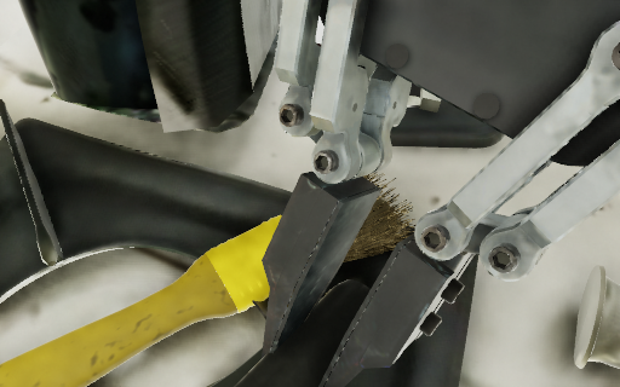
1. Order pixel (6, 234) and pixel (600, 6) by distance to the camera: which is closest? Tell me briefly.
Between pixel (6, 234) and pixel (600, 6), the lens is nearest to pixel (600, 6).
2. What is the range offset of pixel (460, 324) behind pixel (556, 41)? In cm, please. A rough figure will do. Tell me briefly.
With pixel (556, 41) set to zero depth, pixel (460, 324) sits at 10 centimetres.
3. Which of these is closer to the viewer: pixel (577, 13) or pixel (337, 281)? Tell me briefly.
Out of pixel (577, 13) and pixel (337, 281), closest to the camera is pixel (577, 13).
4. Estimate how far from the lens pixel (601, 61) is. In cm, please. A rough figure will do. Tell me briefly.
The distance between the lens and pixel (601, 61) is 8 centimetres.
